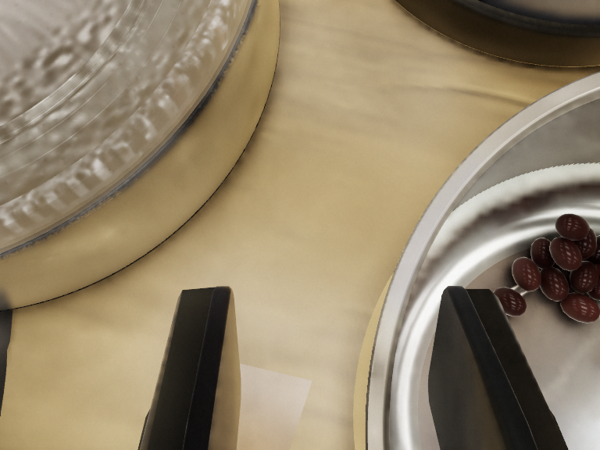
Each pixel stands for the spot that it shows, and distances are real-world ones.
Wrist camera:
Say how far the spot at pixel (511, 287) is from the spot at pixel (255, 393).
They're about 0.066 metres apart.

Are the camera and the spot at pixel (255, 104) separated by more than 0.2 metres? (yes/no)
no

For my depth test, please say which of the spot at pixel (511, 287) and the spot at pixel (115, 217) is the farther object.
The spot at pixel (511, 287).

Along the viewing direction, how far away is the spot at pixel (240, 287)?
The spot at pixel (240, 287) sits about 0.145 metres away.

